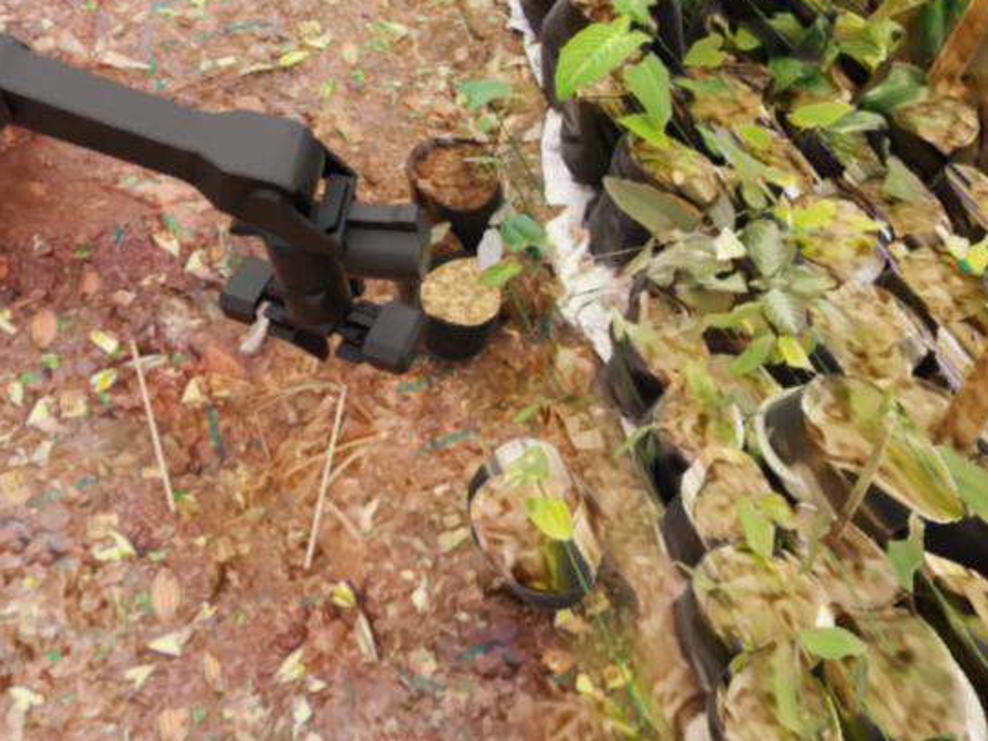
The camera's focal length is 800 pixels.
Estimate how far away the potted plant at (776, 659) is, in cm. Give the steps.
Real span ~ 16.7 cm
Edges: (744, 541), (796, 733)
Apparent span = sqrt((796 - 744)**2 + (733 - 541)**2) = 199 px
Distance from the camera = focal length * real span / apparent span = 800 * 16.7 / 199 = 67.1 cm
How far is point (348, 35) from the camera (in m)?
1.185
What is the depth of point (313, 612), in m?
0.814
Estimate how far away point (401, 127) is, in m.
1.111
